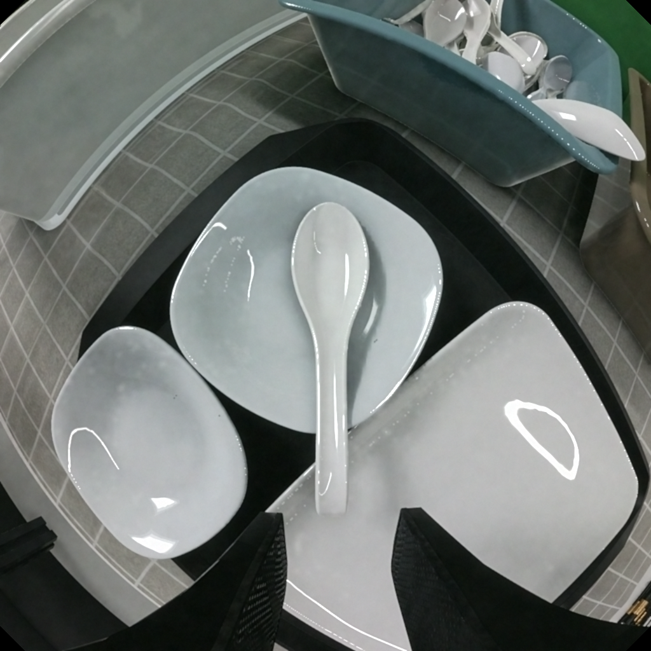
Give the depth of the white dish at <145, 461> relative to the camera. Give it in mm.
155 mm
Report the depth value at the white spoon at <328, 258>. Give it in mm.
165 mm
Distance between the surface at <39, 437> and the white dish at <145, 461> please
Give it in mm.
130 mm
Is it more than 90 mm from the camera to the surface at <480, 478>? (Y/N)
Y
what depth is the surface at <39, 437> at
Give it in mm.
164 mm
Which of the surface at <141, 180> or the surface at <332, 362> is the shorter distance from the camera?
The surface at <332, 362>
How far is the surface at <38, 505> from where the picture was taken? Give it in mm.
180 mm
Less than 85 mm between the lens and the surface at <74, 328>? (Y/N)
N
